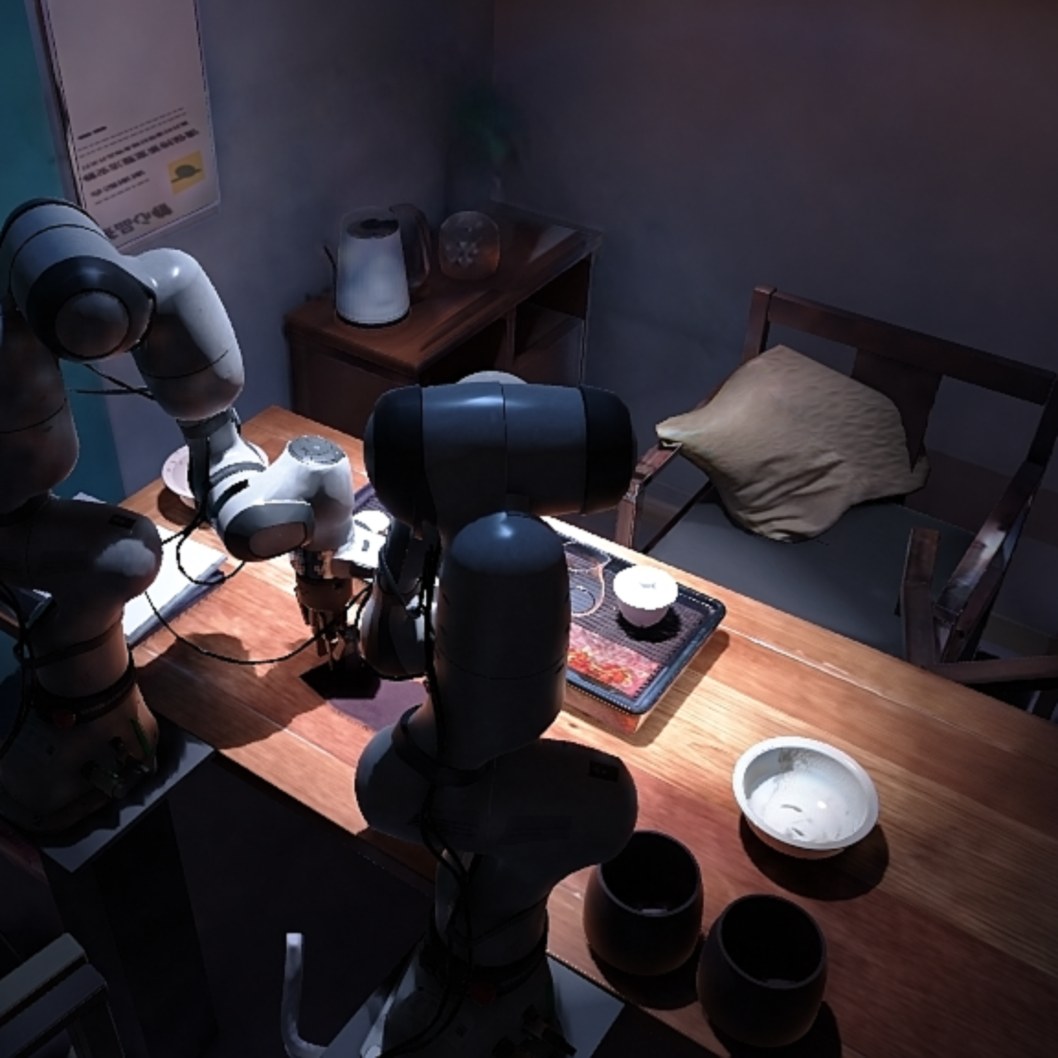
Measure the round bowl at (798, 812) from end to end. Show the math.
Physical size ≈ 16.8 cm
Opposite edges: (754, 745), (852, 844)
Size in the image = √((852 - 754)² + (844 - 745)²) = 139 px
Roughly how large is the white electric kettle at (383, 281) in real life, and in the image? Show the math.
Physical size ≈ 22.9 cm
Opposite edges: (383, 209), (383, 328)
Size in the image = 328 - 209 = 119 px
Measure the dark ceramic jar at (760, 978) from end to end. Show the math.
Physical size ≈ 15.2 cm
Opposite edges: (744, 1042), (781, 896)
Size in the image = √((781 - 744)² + (1042 - 896)²) = 151 px
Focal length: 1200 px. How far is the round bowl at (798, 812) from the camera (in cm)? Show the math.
Distance from the camera = focal length · physical size / size in the image = 1200 · 16.8 / 139 = 145.0 cm
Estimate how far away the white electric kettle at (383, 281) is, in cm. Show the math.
Distance from the camera = focal length · physical size / size in the image = 1200 · 22.9 / 119 = 230.9 cm
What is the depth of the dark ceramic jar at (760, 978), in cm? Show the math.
Distance from the camera = focal length · physical size / size in the image = 1200 · 15.2 / 151 = 120.8 cm
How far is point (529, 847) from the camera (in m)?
1.045
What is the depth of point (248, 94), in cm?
214.9
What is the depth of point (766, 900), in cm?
128.2
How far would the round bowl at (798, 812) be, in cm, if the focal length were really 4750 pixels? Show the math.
Distance from the camera = focal length · physical size / size in the image = 4750 · 16.8 / 139 = 574.1 cm
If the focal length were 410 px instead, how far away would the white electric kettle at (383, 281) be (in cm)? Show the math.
Distance from the camera = focal length · physical size / size in the image = 410 · 22.9 / 119 = 78.9 cm
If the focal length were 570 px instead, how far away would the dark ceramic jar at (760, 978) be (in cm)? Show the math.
Distance from the camera = focal length · physical size / size in the image = 570 · 15.2 / 151 = 57.4 cm
